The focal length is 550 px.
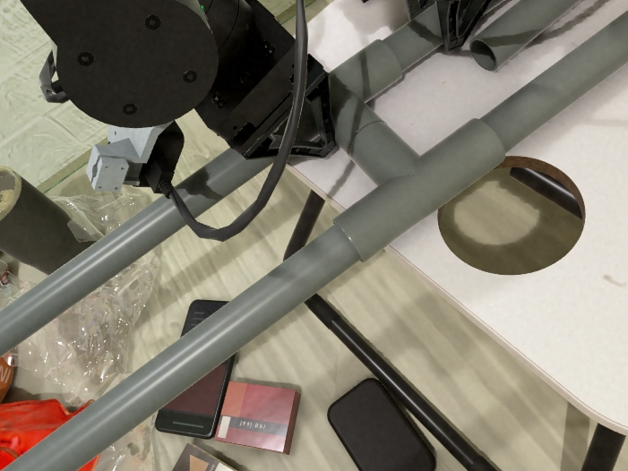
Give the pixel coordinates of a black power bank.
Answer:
(357,418)

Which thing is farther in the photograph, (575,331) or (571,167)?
(571,167)

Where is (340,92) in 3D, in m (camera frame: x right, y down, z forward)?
(0.018, -0.096, 0.372)

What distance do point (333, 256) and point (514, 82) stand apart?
0.177 metres

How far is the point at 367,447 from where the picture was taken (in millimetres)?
510

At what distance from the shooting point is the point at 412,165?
0.325 meters

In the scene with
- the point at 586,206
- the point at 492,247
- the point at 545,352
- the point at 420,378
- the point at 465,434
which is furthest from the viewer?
the point at 492,247

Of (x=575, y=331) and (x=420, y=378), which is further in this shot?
(x=420, y=378)

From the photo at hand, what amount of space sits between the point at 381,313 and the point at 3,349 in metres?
0.353

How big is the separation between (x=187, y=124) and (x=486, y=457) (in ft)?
1.966

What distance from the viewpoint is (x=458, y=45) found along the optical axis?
15.68 inches

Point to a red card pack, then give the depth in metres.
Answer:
(246, 407), 0.561 metres

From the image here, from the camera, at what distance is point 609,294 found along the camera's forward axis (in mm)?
288

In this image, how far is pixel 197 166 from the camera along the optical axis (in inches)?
30.63

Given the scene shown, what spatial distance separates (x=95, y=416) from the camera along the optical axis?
310 mm

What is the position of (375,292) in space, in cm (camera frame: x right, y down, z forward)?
(6.7, 6.2, 60.1)

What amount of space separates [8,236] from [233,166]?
381 millimetres

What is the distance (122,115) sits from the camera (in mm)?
211

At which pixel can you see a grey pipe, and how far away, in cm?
(405, 47), 38.2 cm

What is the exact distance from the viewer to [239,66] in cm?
29.8
